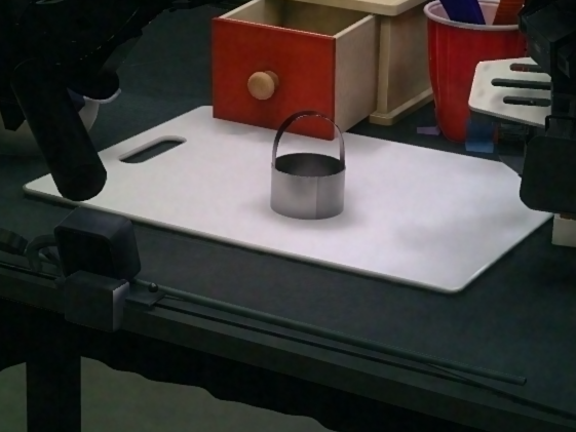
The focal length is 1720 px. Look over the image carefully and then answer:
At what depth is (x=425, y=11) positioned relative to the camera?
4.734 ft

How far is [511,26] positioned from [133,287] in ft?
1.450

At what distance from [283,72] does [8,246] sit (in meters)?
0.371

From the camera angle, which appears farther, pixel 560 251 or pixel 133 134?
pixel 133 134

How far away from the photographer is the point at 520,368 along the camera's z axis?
1.045 metres

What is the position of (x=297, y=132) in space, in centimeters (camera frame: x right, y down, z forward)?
(0.8, -7.0, 145.3)

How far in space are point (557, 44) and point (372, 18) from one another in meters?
0.386

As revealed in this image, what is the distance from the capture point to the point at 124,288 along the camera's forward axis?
1.119 metres

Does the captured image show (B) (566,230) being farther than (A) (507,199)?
No

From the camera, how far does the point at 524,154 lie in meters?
1.206

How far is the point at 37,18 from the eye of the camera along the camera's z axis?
0.802m

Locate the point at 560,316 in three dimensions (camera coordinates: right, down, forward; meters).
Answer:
(0.178, 0.066, 1.123)

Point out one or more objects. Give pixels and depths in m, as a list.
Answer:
- metal cylinder (319,191): 1.252 m

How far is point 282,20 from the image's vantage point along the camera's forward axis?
1559 millimetres

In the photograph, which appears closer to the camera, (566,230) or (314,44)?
(566,230)

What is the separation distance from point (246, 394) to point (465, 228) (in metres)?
0.882

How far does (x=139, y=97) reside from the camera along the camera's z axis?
5.106 feet

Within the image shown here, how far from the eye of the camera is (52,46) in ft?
2.635
